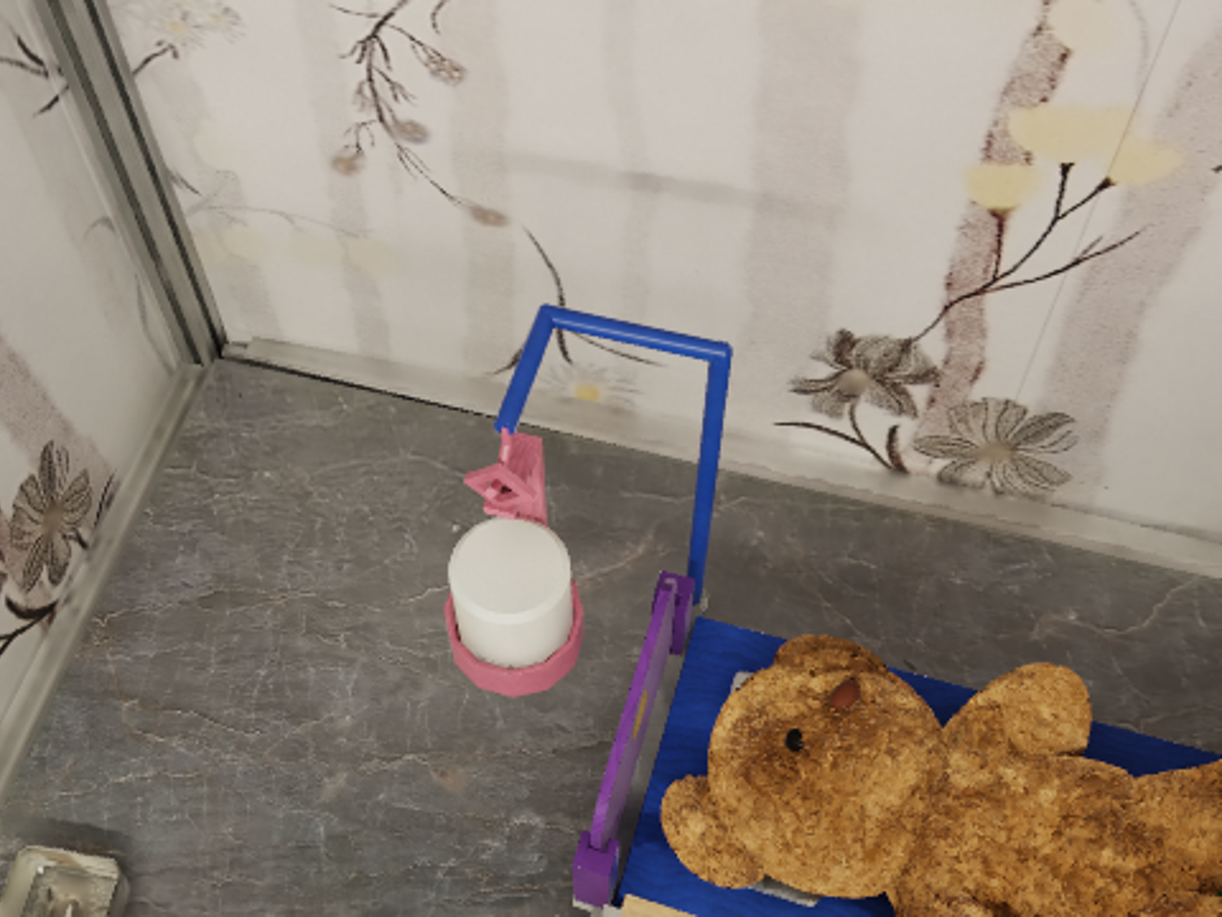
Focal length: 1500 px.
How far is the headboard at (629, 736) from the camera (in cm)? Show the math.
Real span ~ 15.3 cm
Opposite edges: (597, 848), (675, 580)
Span in the image = sqrt((675 - 597)**2 + (848 - 580)**2) = 279 px
Depth = focal length * real span / span in the image = 1500 * 15.3 / 279 = 82.3 cm
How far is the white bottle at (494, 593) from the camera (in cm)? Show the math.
Real span ~ 6.1 cm
Opposite edges: (453, 597), (570, 588)
Span in the image = sqrt((570 - 453)**2 + (597 - 588)**2) = 117 px
Depth = focal length * real span / span in the image = 1500 * 6.1 / 117 = 78.2 cm
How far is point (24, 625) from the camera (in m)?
1.069
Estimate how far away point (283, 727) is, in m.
1.001
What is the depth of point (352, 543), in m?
1.069
